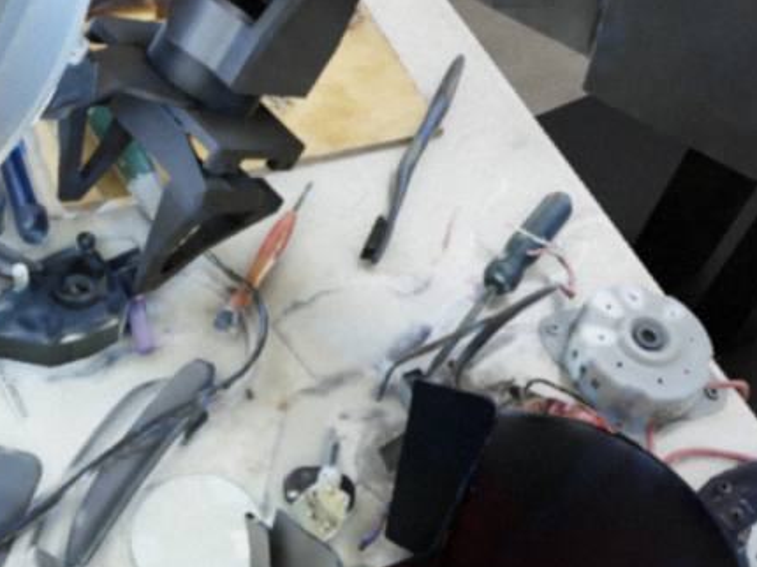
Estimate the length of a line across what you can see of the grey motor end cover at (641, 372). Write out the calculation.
Actual size ~ 7.8 cm
Endpoints: (600, 288), (666, 423)
Size in the image = sqrt((666 - 600)**2 + (423 - 288)**2) = 150 px
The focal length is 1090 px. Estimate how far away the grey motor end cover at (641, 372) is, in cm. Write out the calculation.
Depth = focal length * actual size / size in the image = 1090 * 7.8 / 150 = 56.7 cm
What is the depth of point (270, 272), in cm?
60.5
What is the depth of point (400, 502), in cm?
47.0
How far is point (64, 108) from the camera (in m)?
0.435
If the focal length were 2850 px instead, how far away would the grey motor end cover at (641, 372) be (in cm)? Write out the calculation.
Depth = focal length * actual size / size in the image = 2850 * 7.8 / 150 = 148.2 cm
